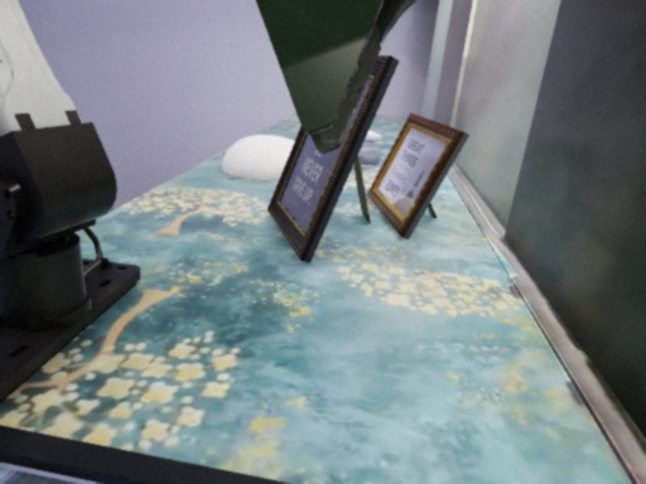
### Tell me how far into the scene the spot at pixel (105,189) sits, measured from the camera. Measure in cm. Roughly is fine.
35cm from the camera.

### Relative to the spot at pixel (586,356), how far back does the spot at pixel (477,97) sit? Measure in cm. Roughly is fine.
Depth difference is 65cm.

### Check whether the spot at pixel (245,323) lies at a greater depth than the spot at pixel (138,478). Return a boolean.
true

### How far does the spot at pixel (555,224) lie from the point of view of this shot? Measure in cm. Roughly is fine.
Estimated at 51cm.

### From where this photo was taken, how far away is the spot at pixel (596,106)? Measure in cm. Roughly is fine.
It's 45cm away.

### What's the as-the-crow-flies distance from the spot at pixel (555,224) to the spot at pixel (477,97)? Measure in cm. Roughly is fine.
About 64cm, straight-line.

